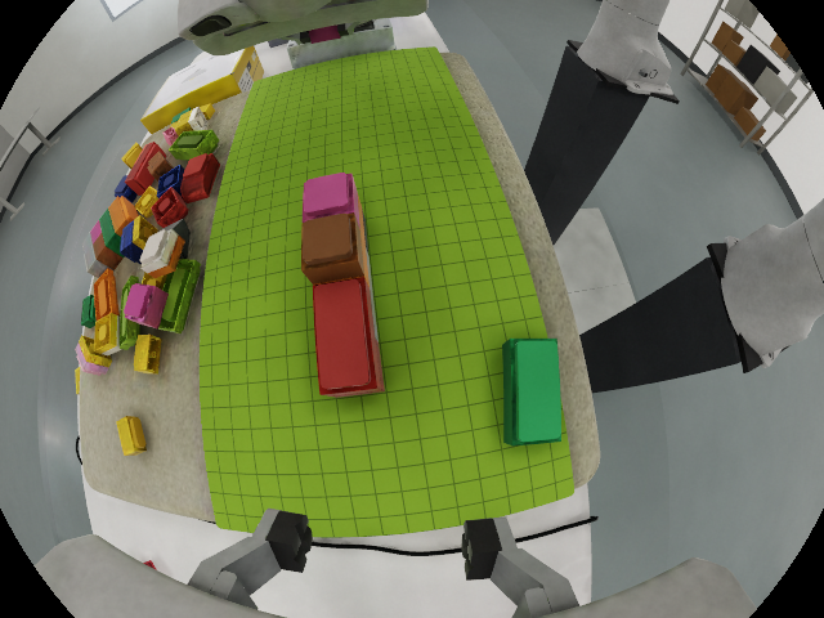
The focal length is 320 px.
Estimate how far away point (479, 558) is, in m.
0.075
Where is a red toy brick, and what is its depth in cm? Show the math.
Pixel: (339, 308)
Opposite edges: (337, 280), (350, 393)
Apparent size = √((350 - 337)² + (393 - 280)²) = 114 px
Real size ≈ 6.3 cm
Depth = focal length × real size / apparent size = 320 × 6.3 / 114 = 17.7 cm
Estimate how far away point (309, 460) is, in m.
0.179
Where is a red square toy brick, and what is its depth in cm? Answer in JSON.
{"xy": [170, 206], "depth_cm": 23.9}
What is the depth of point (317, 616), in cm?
17.9
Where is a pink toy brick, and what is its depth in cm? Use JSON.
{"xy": [153, 304], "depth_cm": 19.8}
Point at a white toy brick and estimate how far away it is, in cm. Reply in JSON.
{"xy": [165, 260], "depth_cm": 19.7}
